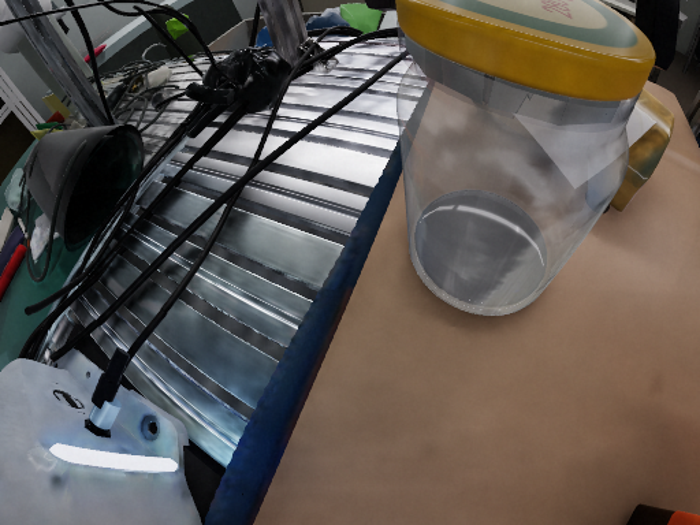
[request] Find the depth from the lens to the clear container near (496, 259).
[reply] 96 millimetres
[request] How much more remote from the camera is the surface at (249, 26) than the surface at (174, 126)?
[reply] 698 millimetres
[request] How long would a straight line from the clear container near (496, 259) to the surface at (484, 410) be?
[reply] 77 millimetres
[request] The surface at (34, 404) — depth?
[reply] 98 millimetres
